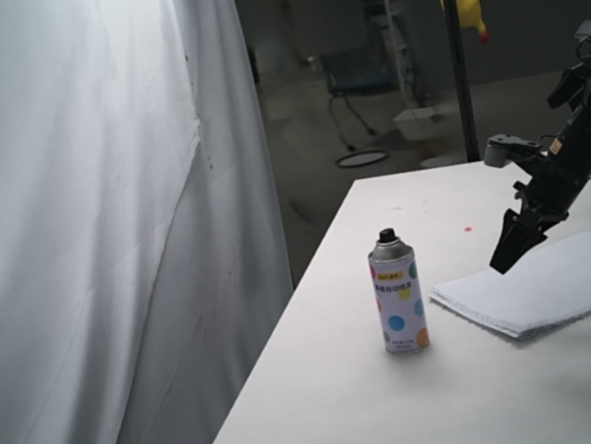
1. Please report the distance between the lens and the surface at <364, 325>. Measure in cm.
Roughly 114.3 cm.
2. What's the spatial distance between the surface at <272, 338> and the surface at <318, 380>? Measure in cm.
Roughly 16.4 cm.
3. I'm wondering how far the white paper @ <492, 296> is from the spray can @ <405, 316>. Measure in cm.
Roughly 18.0 cm.
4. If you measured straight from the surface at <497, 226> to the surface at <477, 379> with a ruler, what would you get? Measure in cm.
Roughly 52.8 cm.
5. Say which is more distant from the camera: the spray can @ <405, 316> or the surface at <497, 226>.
The surface at <497, 226>.
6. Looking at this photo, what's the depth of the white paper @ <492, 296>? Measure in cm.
Roughly 112.4 cm.
